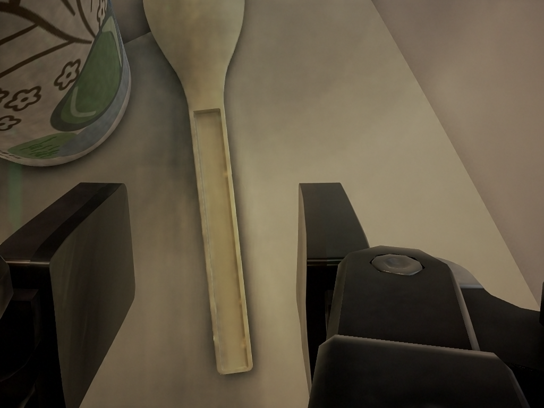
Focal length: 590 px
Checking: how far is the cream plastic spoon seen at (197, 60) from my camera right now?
roughly 20.1 centimetres
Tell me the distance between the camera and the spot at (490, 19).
roughly 21.4 centimetres
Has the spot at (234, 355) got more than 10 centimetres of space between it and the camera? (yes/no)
yes
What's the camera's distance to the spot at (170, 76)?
roughly 20.6 centimetres
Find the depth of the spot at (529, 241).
roughly 20.2 centimetres
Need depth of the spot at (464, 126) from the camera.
roughly 20.8 centimetres
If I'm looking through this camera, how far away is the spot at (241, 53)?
roughly 20.8 centimetres
